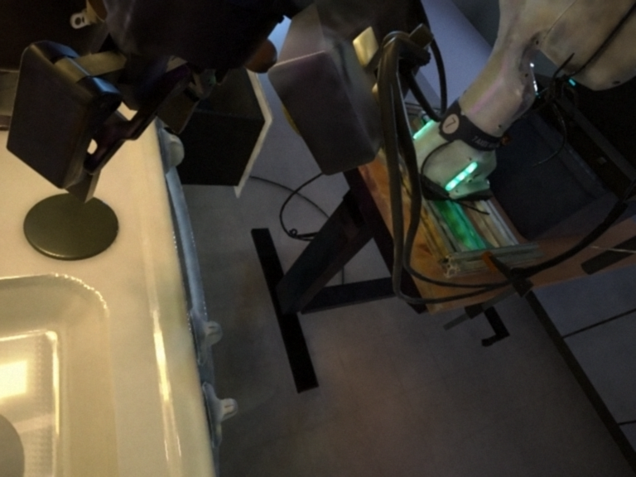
Operator: Measure the burner cap @ (68,233) to the blue-grey bar @ (195,291), straight line.
Robot: 209 millimetres.
Operator: What's the depth of the blue-grey bar @ (195,291) in this frame?
Robot: 490 millimetres.
Operator: If I'm looking through this camera, how far away is the burner cap @ (68,233)?
Robot: 299 millimetres.
Operator: how far away is the surface at (71,403) from the camera in this shot
Robot: 265 millimetres.
Operator: Checking: how far is the surface at (122,238) from my camera right now?
Robot: 320 millimetres.
Operator: What's the range from the camera to the surface at (225,440)?
Robot: 1081 millimetres.
Operator: does the camera sit more than 600 millimetres from the surface at (580,103)
Answer yes or no.
Robot: Yes.
